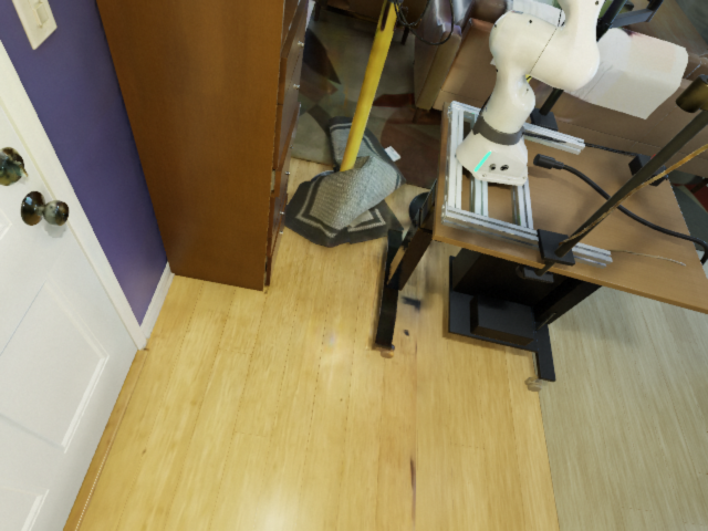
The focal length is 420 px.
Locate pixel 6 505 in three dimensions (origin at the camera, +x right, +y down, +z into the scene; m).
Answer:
(-0.803, 0.553, 0.962)

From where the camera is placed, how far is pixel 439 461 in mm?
1615

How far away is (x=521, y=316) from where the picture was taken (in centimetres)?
175.7

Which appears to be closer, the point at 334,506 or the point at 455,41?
the point at 334,506

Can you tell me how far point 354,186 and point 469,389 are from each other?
3.465 feet

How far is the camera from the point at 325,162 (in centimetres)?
234.6

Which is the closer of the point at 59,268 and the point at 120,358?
the point at 59,268

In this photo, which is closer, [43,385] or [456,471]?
[43,385]

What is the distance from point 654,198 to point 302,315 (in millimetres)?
1373

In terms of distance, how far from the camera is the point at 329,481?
4.903 ft

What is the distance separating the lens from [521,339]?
172.0 cm

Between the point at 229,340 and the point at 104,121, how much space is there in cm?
94.0

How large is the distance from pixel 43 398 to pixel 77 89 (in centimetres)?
74.2

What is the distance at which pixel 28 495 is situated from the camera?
104.8cm

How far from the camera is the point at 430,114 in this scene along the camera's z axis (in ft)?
9.234

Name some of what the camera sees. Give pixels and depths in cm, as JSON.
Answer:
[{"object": "yellow tube", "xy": [366, 102], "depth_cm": 171.5}, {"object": "drawer", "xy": [281, 113], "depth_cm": 108.1}]

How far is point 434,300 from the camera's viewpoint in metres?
2.015

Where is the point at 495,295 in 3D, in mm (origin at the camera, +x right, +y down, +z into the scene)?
(619, 134, 1829)
